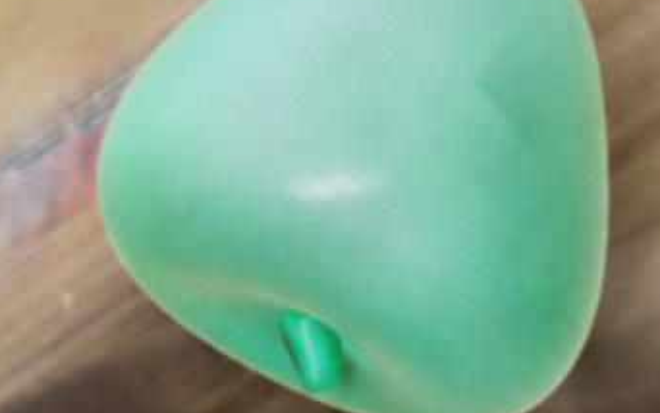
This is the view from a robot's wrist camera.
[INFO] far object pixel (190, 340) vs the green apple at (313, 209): pixel (190, 340)
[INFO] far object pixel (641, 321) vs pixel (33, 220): pixel (33, 220)
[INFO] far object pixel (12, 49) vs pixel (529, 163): pixel (12, 49)
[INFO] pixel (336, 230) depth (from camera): 10.2 cm
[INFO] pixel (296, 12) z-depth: 11.2 cm
